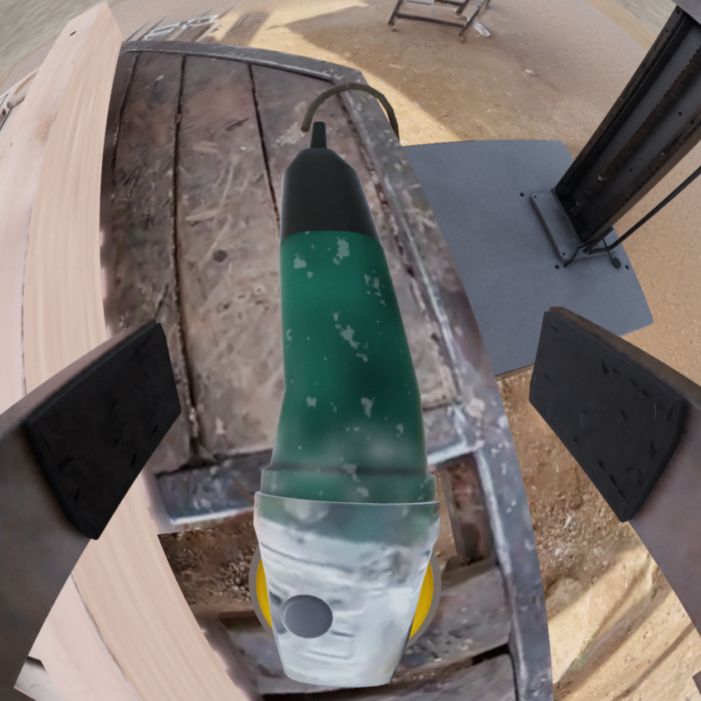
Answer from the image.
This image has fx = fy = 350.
Is the green angle grinder near 357,528 nearer the camera than the point at 71,249 is? Write 1 for yes and 0 for no.
1
Which is more close to camera, the point at 594,464 or the dark grinder power cord near 314,107?
I'd say the point at 594,464.
In terms of distance from the camera, does the point at 323,478 exceed the point at 325,175? Write 1 for yes and 0 for no.
0
Report the depth value at the point at 362,303. Measure in centimeters. Round it.
The camera is 14 centimeters from the point at 362,303.
Tell me the distance between the camera and the point at 286,286. Measure in centimeters. Round it.
15 centimeters or so.
Can you tell how far the point at 318,328 is from the camera in centimeters? Round it.
About 14 centimeters.
What's the length of the vector from the green angle grinder near 357,528 to the dark grinder power cord near 314,107 in centimeters? Round it.
That's roughly 27 centimeters.
